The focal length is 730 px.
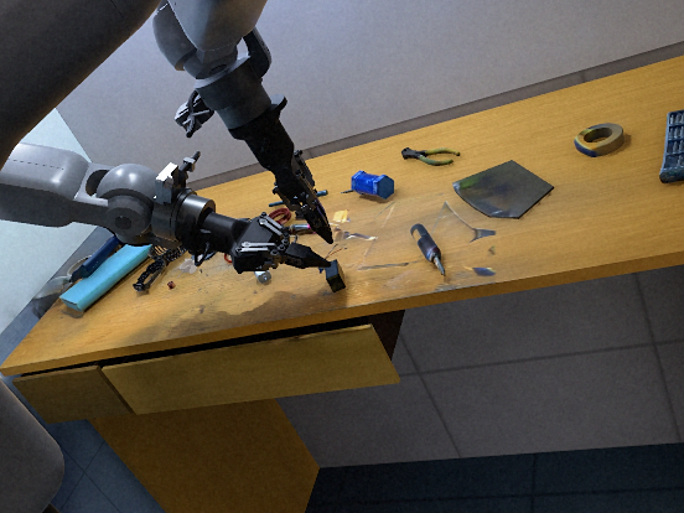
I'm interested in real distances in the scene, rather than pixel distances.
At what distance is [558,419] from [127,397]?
970 mm

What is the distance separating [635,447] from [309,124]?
101.6 centimetres

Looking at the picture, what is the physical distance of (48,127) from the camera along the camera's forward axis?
1428 mm

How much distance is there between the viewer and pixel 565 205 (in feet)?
2.95

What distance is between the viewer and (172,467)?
1461 millimetres

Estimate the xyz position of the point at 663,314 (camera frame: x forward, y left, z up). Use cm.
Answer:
(138.4, -61.5, -11.0)

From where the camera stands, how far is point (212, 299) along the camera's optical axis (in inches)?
42.62

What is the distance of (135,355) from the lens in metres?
1.13

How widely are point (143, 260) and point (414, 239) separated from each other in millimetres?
552

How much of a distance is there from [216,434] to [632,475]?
0.91 meters

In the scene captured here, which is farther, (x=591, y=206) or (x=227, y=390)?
(x=227, y=390)

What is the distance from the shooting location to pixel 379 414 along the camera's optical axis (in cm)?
177.0

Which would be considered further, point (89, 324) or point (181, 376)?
point (89, 324)

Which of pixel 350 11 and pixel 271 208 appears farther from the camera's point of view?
pixel 271 208

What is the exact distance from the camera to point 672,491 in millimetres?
1495

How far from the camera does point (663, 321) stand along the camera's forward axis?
4.576 ft

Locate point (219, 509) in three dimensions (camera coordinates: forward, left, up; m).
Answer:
(1.566, 0.262, -0.544)
